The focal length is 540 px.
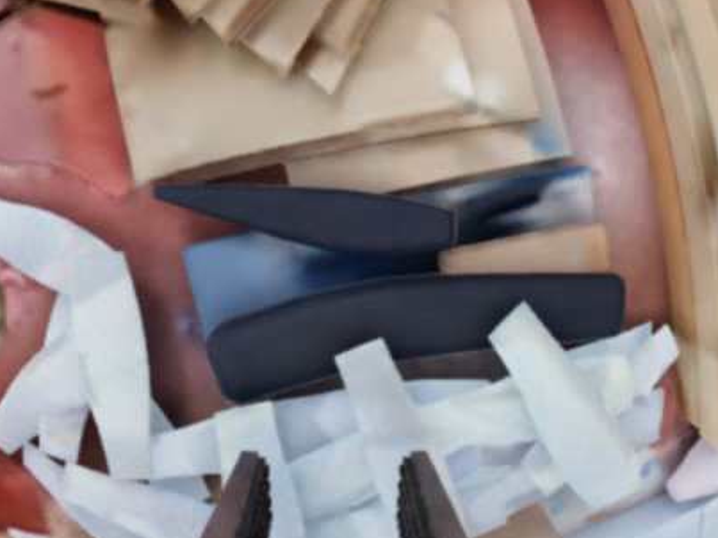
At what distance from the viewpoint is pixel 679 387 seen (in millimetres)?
198

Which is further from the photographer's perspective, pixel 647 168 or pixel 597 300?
pixel 647 168

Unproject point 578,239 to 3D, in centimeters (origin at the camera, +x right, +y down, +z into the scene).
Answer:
(7.2, -1.1, 16.7)

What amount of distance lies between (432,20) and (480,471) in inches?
6.21

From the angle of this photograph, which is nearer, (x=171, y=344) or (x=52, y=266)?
(x=52, y=266)

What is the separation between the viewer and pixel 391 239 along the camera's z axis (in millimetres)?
161

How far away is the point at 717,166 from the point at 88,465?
0.874ft

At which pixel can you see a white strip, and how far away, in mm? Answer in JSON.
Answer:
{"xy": [560, 423], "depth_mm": 151}

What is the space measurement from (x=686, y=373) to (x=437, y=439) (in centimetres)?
11.4

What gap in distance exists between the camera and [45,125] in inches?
6.84

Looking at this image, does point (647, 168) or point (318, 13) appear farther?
point (647, 168)

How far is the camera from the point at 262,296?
17.8 cm

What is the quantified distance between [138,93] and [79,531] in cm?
18.6

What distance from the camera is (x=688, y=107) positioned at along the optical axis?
15.3 cm

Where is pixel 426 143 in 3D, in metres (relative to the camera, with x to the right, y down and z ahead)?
(0.023, -0.042, 0.176)

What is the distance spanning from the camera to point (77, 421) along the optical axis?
17.1cm

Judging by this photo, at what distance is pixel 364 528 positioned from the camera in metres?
0.166

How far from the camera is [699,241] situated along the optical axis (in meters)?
0.167
